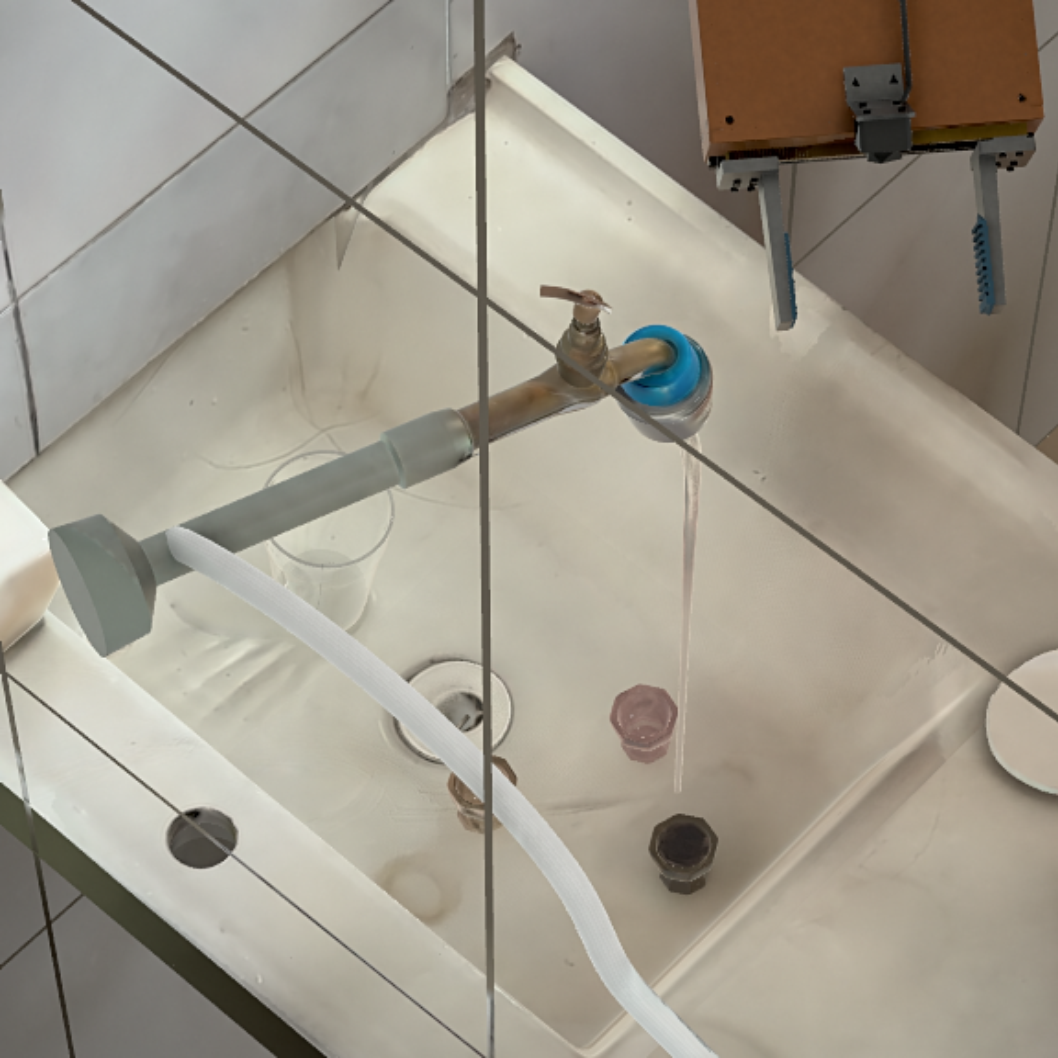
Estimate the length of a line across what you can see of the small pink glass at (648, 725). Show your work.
Physical size: about 3.9 cm
Edge pixels: (630, 688), (662, 752)
Size in pixels = sqrt((662 - 630)^2 + (752 - 688)^2) = 72 px
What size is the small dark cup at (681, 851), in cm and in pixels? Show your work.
Physical size: about 4.1 cm
Edge pixels: (672, 890), (690, 815)
Size in pixels = sqrt((690 - 672)^2 + (890 - 815)^2) = 77 px
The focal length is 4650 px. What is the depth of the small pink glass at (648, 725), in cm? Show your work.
Distance from the camera = focal length * physical size / size in pixels = 4650 * 3.9 / 72 = 251.9 cm
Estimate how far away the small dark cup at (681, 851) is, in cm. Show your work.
Distance from the camera = focal length * physical size / size in pixels = 4650 * 4.1 / 77 = 247.6 cm
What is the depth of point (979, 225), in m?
2.174
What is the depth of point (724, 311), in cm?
246.4
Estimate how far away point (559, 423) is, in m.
2.468
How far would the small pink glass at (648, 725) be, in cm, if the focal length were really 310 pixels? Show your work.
Distance from the camera = focal length * physical size / size in pixels = 310 * 3.9 / 72 = 16.8 cm
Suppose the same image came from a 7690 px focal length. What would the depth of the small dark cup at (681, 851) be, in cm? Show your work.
Distance from the camera = focal length * physical size / size in pixels = 7690 * 4.1 / 77 = 409.5 cm
